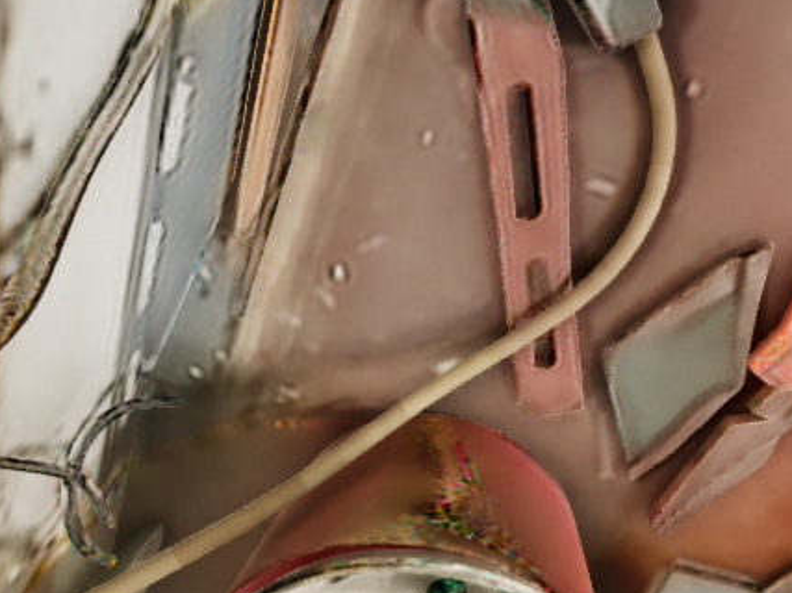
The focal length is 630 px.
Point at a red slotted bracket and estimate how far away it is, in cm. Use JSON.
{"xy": [505, 28], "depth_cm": 18.4}
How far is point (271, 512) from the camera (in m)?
0.193
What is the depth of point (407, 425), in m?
0.236
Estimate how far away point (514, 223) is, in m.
0.208
